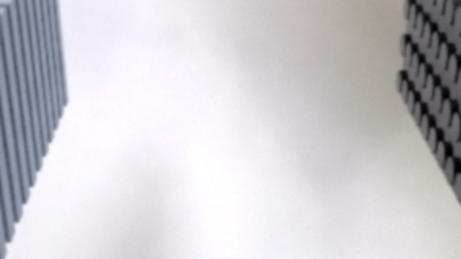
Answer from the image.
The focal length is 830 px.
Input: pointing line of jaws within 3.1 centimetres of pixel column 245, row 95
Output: No
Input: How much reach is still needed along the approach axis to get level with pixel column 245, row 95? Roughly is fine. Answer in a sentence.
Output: Depth-wise, along the approach, pixel column 245, row 95 lies in front of the fingers by 12 centimetres.
